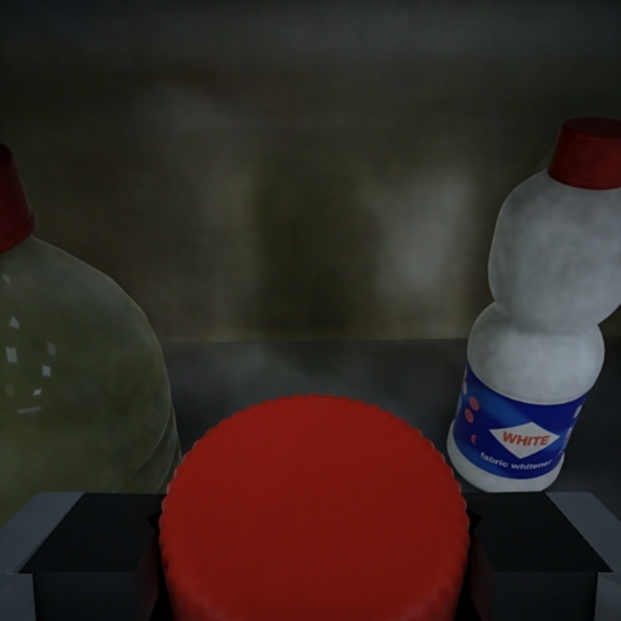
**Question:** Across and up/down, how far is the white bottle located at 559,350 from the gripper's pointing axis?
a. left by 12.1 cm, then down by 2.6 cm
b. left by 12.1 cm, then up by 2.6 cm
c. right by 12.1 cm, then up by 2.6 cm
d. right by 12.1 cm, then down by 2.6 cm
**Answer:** d

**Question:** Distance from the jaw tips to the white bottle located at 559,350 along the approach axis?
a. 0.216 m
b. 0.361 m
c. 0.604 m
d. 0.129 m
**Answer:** a

